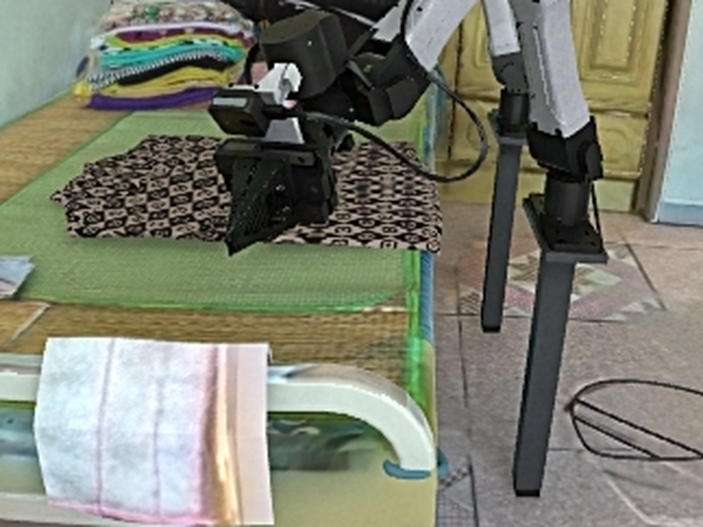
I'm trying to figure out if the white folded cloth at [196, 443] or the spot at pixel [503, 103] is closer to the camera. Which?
The white folded cloth at [196, 443] is nearer the lens.
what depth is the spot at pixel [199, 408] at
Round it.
Roughly 0.56 metres.
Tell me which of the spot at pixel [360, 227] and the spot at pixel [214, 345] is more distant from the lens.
The more distant is the spot at pixel [360, 227].
